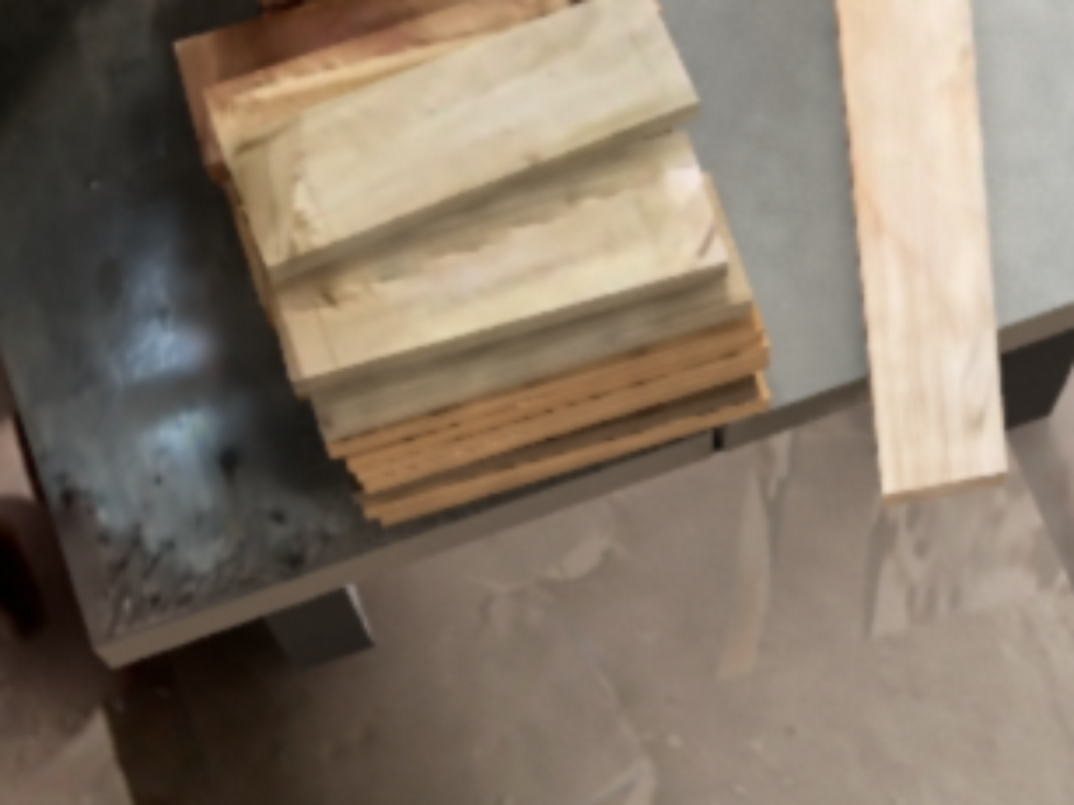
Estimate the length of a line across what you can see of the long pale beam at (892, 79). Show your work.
True span ≈ 8.1 cm
Edge pixels: (843, 84), (975, 72)
Apparent span = √((975 − 843)² + (84 − 72)²) = 133 px
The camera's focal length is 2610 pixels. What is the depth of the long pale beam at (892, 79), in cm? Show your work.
Depth = focal length × true span / apparent span = 2610 × 8.1 / 133 = 159.0 cm
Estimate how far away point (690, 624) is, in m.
2.392
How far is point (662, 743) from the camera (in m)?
2.361
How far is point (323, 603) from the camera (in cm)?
223.1
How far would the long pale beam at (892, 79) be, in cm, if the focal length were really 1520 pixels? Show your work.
Depth = focal length × true span / apparent span = 1520 × 8.1 / 133 = 92.6 cm
